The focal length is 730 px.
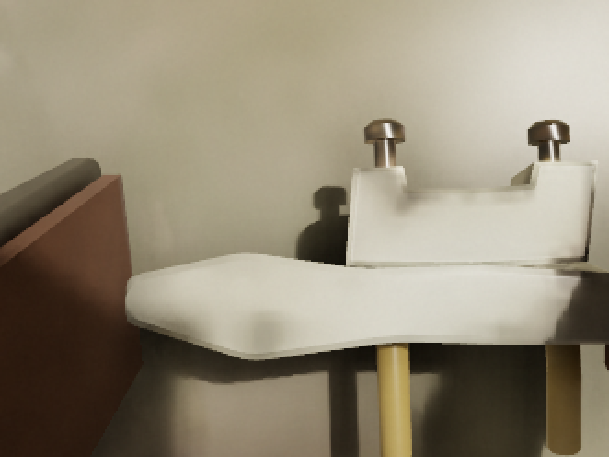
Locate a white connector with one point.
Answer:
[512,288]

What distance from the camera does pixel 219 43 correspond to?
0.366ft

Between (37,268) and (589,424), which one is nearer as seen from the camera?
(37,268)

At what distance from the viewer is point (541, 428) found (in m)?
0.11

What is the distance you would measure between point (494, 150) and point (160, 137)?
5.0 cm

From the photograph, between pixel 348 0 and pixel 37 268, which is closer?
pixel 37 268

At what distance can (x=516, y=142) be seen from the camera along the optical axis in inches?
4.25

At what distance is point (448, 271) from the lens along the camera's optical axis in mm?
81

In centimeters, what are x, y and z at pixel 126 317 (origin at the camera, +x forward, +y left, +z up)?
(8.5, 2.0, -1.0)

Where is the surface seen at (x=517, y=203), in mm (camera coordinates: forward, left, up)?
(82, -24, 3)

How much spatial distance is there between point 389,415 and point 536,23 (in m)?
0.06

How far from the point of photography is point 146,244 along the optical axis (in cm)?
11.1

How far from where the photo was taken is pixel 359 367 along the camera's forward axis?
10.8 centimetres

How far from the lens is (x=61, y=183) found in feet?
0.25

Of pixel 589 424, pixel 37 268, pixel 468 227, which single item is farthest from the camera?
pixel 589 424

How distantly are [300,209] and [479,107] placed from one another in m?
0.03

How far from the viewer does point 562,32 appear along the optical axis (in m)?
0.11

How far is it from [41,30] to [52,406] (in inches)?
2.71
